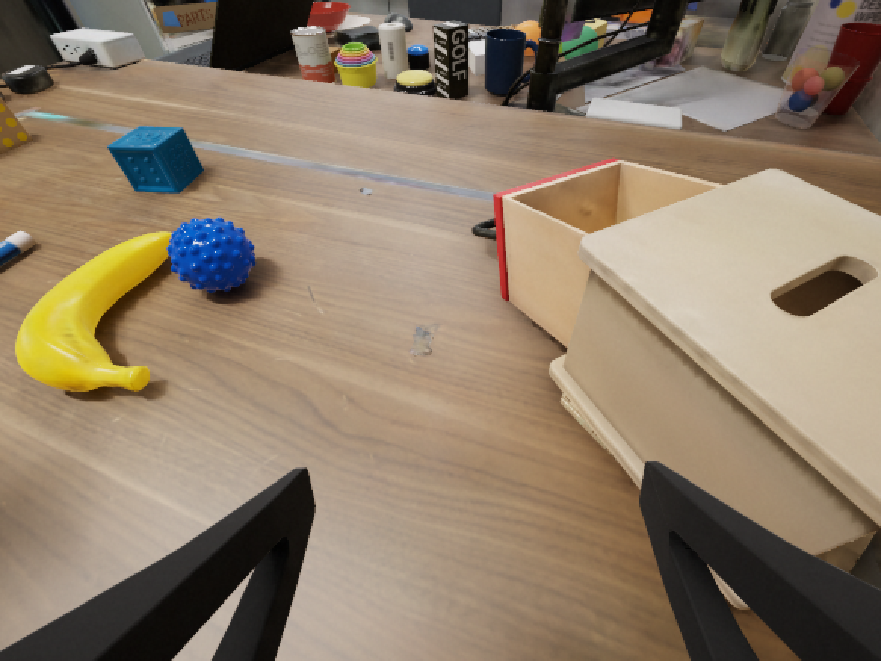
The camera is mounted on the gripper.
the blue spiky ball at pixel (210, 248) horizontal offset from tool tip: Left: 8 in.
gripper translation to the point at (686, 191): Right: 6 in / up: 2 in / forward: 8 in.
the yellow banana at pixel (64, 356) offset left or right of the fingertips: Left: 10 in.
